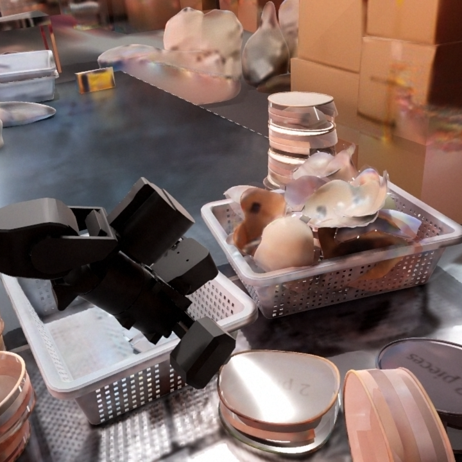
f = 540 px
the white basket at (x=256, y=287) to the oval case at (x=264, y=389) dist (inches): 8.7
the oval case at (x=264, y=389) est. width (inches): 6.1
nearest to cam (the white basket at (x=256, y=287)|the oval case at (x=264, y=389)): oval case
